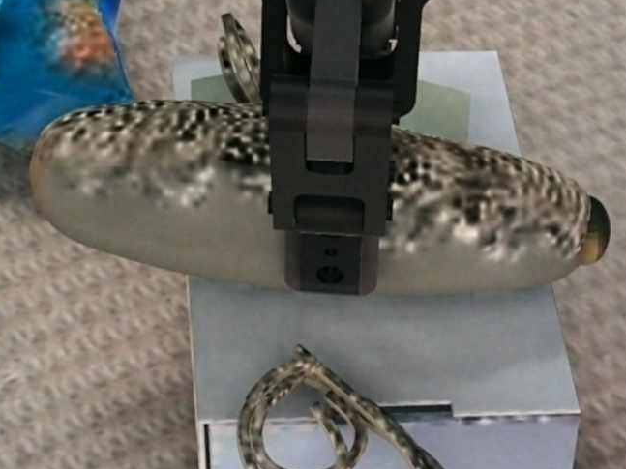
3D distance between the blue snack packet near (74, 59) and the spot at (480, 127): 12 cm
closest between the spot at (305, 34) and the blue snack packet near (74, 59): The spot at (305, 34)
nearer the camera, the spot at (500, 111) or the spot at (414, 54): The spot at (414, 54)
depth reading for the spot at (480, 127): 59 cm
